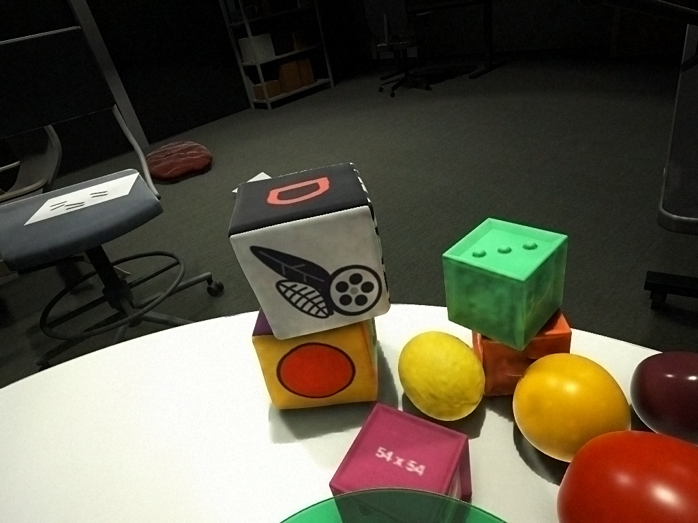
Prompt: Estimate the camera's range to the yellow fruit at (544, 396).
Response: 24cm.

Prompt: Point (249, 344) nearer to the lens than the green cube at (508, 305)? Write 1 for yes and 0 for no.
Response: 0

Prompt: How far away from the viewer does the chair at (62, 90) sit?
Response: 145cm.

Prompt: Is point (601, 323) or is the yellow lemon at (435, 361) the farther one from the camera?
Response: Point (601, 323).

